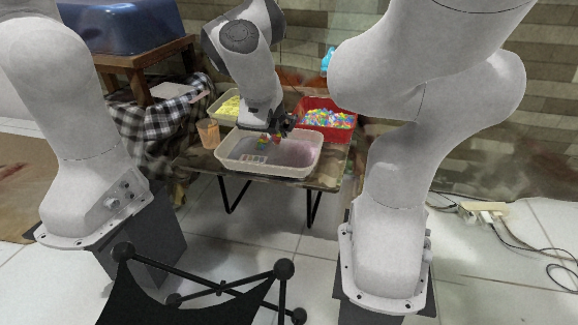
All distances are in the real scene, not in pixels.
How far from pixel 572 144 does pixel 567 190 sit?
0.227 metres

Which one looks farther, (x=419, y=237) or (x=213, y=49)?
(x=213, y=49)

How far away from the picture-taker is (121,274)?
0.576 meters

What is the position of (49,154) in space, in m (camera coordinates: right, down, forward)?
(-1.004, -0.038, 1.348)

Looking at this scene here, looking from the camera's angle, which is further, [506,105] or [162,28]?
[162,28]

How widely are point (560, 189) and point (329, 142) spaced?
2.908 feet

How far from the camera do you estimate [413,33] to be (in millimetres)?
227

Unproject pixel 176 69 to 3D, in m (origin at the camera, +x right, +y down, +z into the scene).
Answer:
(-0.399, -0.341, 1.087)

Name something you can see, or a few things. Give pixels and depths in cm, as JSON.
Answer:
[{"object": "cream power strip", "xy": [469, 219], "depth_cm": 89.0}, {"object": "translucent rectangular tub", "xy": [226, 145], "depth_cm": 82.4}]

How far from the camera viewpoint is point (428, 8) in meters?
0.195

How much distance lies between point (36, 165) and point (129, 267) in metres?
0.842

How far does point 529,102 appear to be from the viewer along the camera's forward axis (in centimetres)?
77.5

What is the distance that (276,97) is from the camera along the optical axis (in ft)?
2.003

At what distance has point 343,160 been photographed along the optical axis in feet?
2.592

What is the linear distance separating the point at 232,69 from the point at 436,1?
40.2cm

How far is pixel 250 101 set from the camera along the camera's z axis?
60.4cm

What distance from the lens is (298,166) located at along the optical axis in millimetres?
764

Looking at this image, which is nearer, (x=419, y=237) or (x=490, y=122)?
(x=490, y=122)
